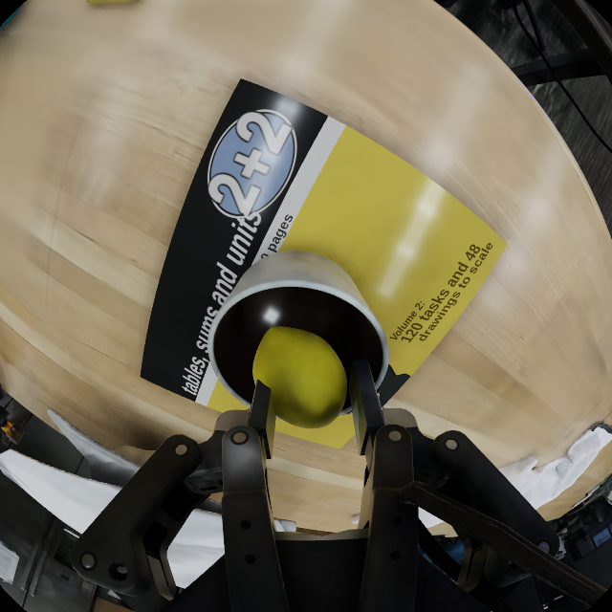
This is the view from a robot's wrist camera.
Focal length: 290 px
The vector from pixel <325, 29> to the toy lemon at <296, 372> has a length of 181 mm.
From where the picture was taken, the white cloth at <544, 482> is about 358 mm away.
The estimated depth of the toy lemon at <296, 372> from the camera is 101 mm.
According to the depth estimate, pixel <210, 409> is 235 mm from the camera.
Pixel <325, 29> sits 107 mm from the camera.
